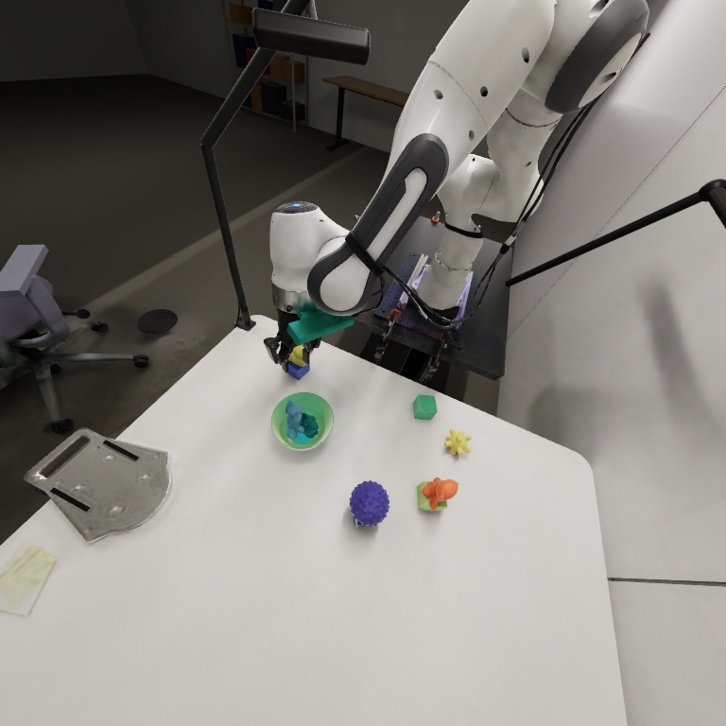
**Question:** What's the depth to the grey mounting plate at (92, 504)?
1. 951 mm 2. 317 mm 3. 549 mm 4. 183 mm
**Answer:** 3. 549 mm

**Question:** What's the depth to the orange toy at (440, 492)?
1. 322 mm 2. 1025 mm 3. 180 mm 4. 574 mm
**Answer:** 4. 574 mm

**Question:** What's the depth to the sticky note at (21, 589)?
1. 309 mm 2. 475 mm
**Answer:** 2. 475 mm

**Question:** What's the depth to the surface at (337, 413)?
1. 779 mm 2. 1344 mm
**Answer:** 1. 779 mm

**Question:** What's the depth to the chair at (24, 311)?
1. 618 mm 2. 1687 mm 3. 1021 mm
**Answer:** 3. 1021 mm

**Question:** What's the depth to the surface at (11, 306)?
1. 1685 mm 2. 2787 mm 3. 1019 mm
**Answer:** 3. 1019 mm

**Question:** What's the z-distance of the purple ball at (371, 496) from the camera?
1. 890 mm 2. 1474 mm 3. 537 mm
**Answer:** 3. 537 mm

